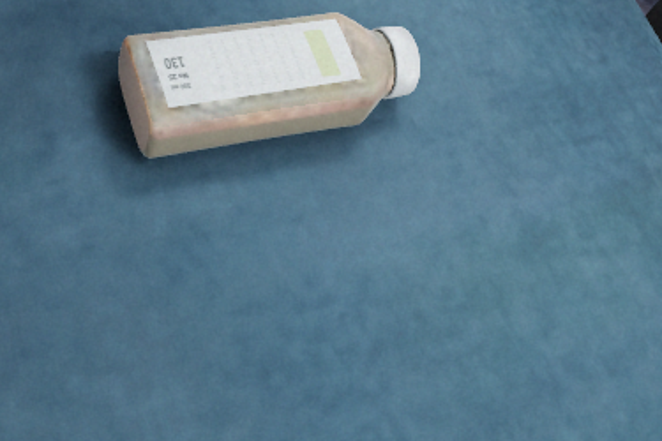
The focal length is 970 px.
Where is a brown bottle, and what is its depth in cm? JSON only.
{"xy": [189, 103], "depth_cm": 48.7}
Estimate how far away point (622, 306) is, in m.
0.54
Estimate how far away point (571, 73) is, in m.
0.63
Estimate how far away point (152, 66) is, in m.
0.49
